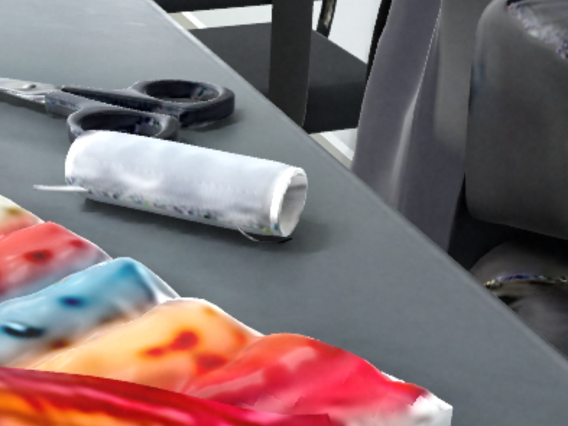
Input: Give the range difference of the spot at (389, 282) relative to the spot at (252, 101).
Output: -10.3 cm
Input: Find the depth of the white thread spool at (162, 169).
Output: 21.8 cm
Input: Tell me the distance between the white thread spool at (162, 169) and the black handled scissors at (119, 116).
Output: 6.3 cm
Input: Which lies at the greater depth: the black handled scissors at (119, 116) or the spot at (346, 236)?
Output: the black handled scissors at (119, 116)
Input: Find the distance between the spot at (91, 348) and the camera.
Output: 14.2 cm
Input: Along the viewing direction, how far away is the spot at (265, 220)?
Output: 21.0 cm
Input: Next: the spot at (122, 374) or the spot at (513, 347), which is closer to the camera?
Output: the spot at (122, 374)
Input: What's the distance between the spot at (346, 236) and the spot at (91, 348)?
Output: 9.1 cm
